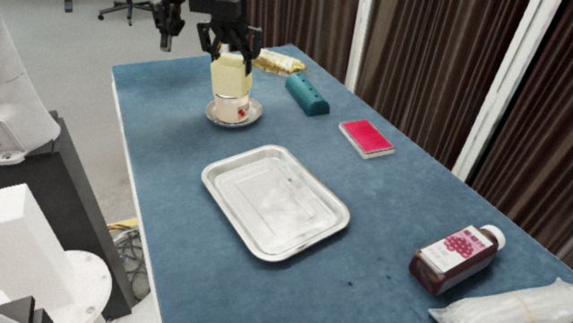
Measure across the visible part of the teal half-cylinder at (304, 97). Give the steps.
Real size ≈ 5.8 cm
Endpoints: (298, 104), (315, 88)
Apparent size = √((315 - 298)² + (104 - 88)²) = 23 px
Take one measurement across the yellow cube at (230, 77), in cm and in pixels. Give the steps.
Real size ≈ 9.6 cm
Endpoints: (228, 95), (234, 53)
Apparent size = √((234 - 228)² + (95 - 53)²) = 42 px
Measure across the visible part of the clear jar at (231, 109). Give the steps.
Real size ≈ 7.5 cm
Endpoints: (215, 110), (248, 109)
Apparent size = √((248 - 215)² + (110 - 109)²) = 33 px
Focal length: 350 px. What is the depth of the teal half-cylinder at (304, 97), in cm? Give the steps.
Depth = focal length · real size / apparent size = 350 · 5.8 / 23 = 88.3 cm
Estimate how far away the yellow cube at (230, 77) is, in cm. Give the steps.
Depth = focal length · real size / apparent size = 350 · 9.6 / 42 = 80.0 cm
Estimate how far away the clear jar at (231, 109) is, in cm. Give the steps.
Depth = focal length · real size / apparent size = 350 · 7.5 / 33 = 79.5 cm
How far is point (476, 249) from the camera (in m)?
0.50
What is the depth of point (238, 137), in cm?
77.3
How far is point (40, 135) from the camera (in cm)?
69.8
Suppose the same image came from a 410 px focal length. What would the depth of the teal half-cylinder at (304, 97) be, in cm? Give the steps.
Depth = focal length · real size / apparent size = 410 · 5.8 / 23 = 103.4 cm
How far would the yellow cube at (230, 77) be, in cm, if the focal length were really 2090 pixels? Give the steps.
Depth = focal length · real size / apparent size = 2090 · 9.6 / 42 = 477.7 cm
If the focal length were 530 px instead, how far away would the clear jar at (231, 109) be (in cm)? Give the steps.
Depth = focal length · real size / apparent size = 530 · 7.5 / 33 = 120.5 cm
